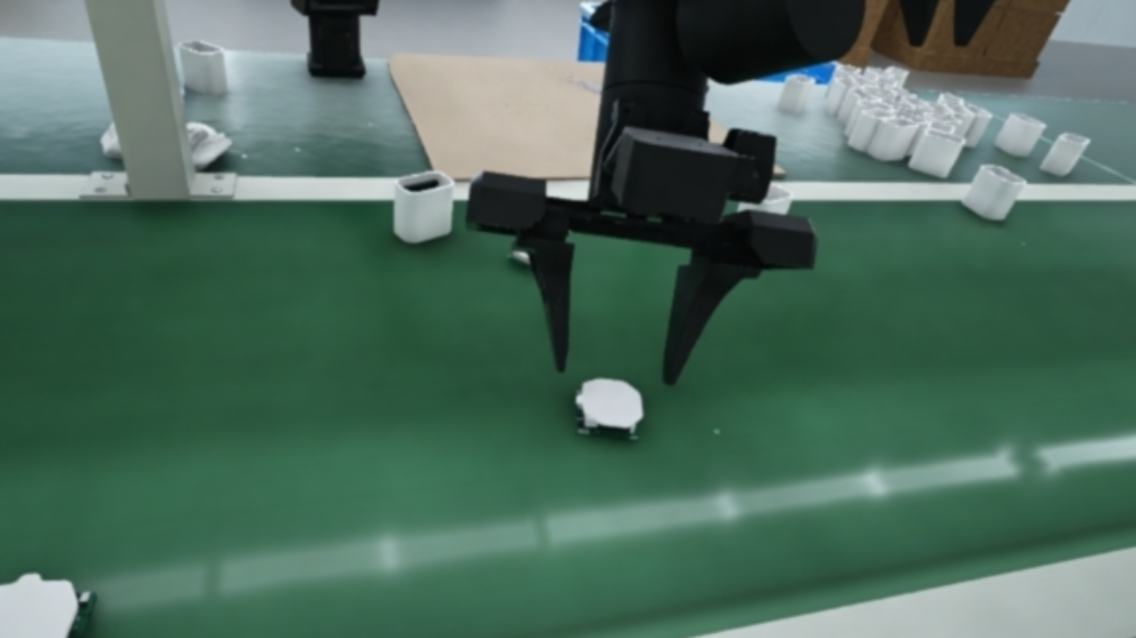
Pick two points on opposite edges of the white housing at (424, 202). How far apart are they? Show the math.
Real size: about 5.1 cm
Endpoints: (424, 172), (424, 239)
Apparent size = 239 - 172 = 67 px
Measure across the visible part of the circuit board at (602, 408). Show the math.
Real size: about 3.7 cm
Endpoints: (575, 405), (641, 413)
Apparent size = sqrt((641 - 575)^2 + (413 - 405)^2) = 66 px
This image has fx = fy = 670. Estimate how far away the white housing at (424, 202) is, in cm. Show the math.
Depth = focal length * real size / apparent size = 670 * 5.1 / 67 = 51.0 cm
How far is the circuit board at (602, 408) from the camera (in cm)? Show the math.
Depth = focal length * real size / apparent size = 670 * 3.7 / 66 = 37.6 cm
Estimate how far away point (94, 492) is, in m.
0.301
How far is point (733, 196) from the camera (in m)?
0.306
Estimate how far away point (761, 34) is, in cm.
28.5
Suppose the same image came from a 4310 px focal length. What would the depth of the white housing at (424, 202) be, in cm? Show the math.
Depth = focal length * real size / apparent size = 4310 * 5.1 / 67 = 328.1 cm
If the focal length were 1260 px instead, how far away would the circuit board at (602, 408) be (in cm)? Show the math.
Depth = focal length * real size / apparent size = 1260 * 3.7 / 66 = 70.6 cm
